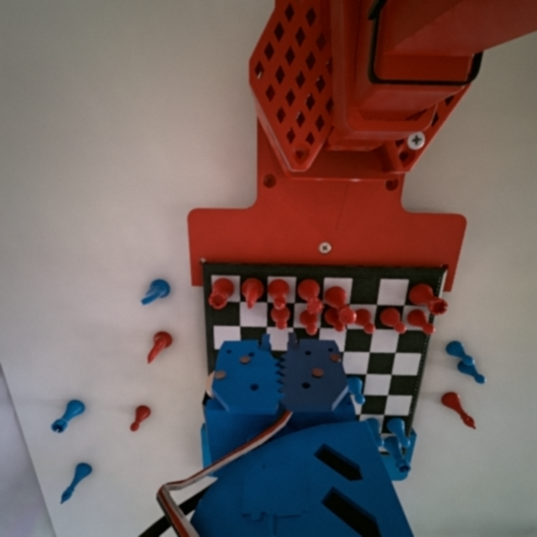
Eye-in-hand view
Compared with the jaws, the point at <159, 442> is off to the left.
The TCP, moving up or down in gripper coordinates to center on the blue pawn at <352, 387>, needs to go 6.2 cm down.
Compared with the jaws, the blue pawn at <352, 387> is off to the right.
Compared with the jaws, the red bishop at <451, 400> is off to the right.
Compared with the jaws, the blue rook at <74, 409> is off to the left.
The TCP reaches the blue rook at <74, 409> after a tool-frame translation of 18.2 cm left, 10.5 cm down and 4.2 cm forward.
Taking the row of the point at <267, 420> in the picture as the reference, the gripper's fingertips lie above it.
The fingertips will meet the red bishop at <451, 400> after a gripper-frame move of 17.4 cm right, 9.3 cm down and 4.0 cm forward.
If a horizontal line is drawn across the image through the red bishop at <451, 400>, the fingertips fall above it.
